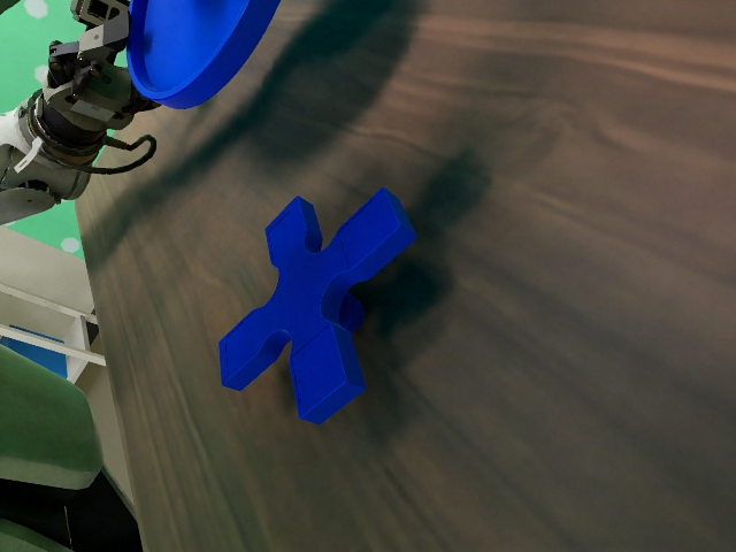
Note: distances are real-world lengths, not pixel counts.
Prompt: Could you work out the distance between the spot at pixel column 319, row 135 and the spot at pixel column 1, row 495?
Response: 372 mm

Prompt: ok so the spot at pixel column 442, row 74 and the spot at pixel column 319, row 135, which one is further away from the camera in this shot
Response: the spot at pixel column 319, row 135

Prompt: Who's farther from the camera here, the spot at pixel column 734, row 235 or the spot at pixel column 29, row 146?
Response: the spot at pixel column 29, row 146

